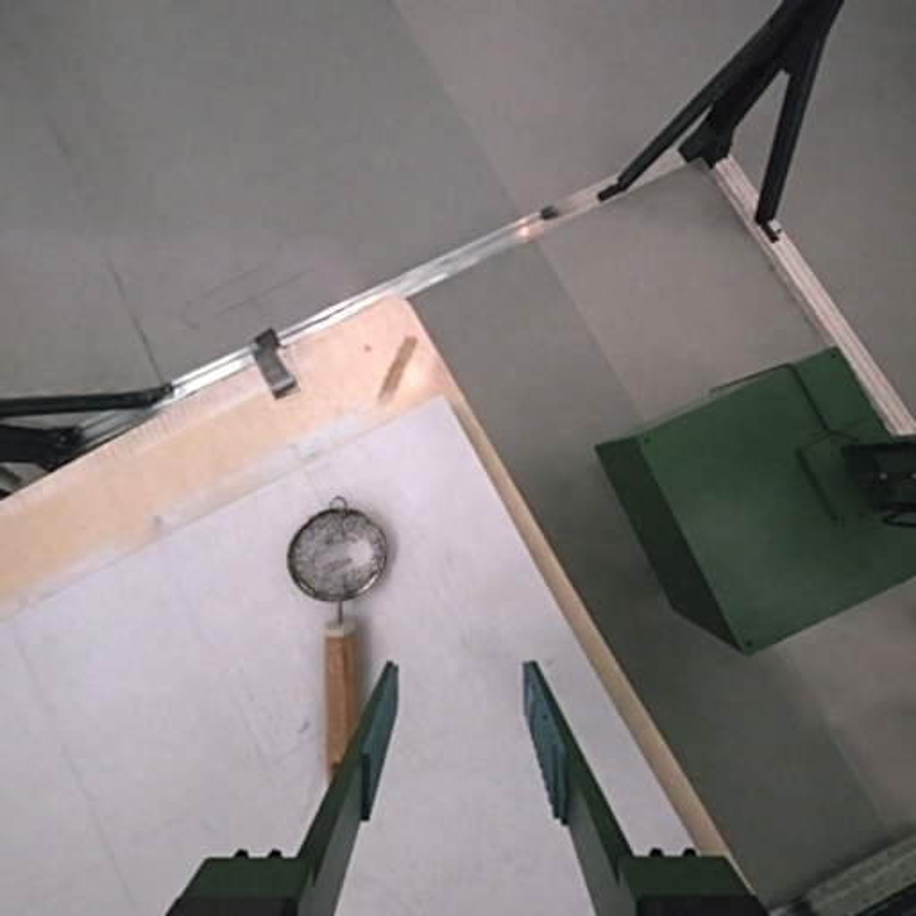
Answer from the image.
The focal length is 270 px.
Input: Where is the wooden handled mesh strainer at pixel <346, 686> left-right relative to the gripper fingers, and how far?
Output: 80 millimeters to the left
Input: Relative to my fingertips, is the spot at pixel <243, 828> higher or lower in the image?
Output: lower
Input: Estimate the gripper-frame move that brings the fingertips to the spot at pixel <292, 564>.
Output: 119 millimeters to the left, then 46 millimeters up, then 49 millimeters forward
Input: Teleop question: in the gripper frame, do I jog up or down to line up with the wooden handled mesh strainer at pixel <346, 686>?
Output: down
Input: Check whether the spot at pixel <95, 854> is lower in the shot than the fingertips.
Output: yes
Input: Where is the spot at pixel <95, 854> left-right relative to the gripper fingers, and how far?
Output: 267 millimeters to the left
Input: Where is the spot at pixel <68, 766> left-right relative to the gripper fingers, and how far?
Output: 293 millimeters to the left
